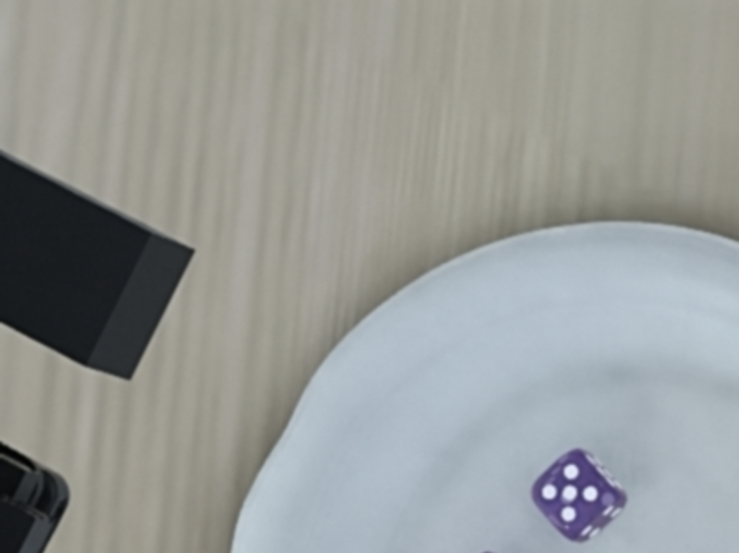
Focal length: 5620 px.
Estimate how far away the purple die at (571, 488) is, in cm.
116.5
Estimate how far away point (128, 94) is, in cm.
115.3
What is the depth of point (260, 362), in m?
1.143
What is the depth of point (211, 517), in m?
1.143
